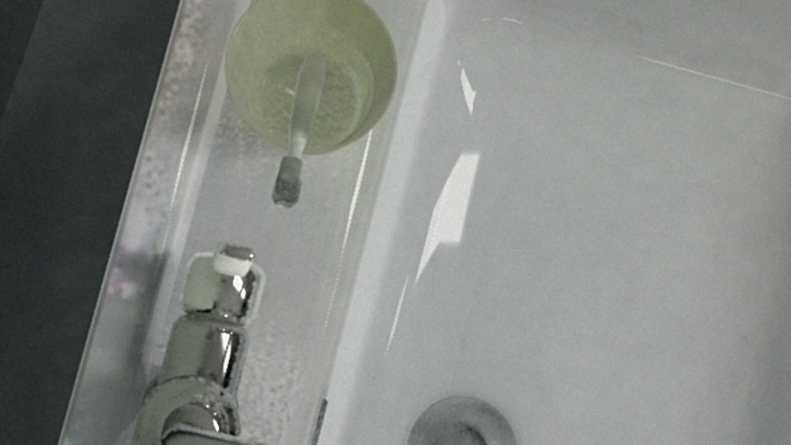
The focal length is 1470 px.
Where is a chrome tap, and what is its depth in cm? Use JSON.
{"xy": [196, 351], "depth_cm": 65.0}
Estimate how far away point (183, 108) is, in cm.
69.4
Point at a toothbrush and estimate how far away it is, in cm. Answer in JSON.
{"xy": [299, 137], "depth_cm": 63.4}
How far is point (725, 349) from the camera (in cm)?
91.9
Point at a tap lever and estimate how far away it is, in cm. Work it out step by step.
Position in the image: (239, 280)
Opposite edges: (185, 272), (262, 291)
Apparent size = √((262 - 185)² + (291 - 272)²) = 79 px
True size ≈ 3.5 cm
Depth = focal length · true size / apparent size = 1470 · 3.5 / 79 = 65.1 cm
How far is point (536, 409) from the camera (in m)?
0.901
